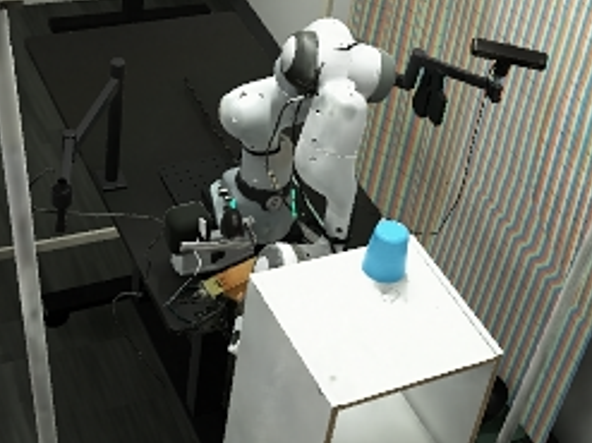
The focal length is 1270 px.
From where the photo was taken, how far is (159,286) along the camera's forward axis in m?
2.77

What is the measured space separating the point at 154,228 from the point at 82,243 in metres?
1.28

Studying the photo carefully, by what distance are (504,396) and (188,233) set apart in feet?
4.29

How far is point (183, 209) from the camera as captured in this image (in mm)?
2684

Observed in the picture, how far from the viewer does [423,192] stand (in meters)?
3.88

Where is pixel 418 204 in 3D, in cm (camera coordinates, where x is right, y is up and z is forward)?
(37.7, 5.2, 390.9)

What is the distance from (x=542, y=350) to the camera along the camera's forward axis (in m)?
3.01

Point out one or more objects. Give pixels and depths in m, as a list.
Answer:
- white shelf cabinet (353, 417): 2.279 m
- cup (382, 262): 2.088 m

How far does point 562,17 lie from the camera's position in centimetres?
308.5

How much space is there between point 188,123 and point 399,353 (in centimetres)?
136.0

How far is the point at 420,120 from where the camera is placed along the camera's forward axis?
12.673 ft

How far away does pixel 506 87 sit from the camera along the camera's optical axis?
3369 mm

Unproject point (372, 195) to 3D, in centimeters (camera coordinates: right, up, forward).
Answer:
(25.4, 8.7, 419.4)

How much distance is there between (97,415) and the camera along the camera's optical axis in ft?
11.89
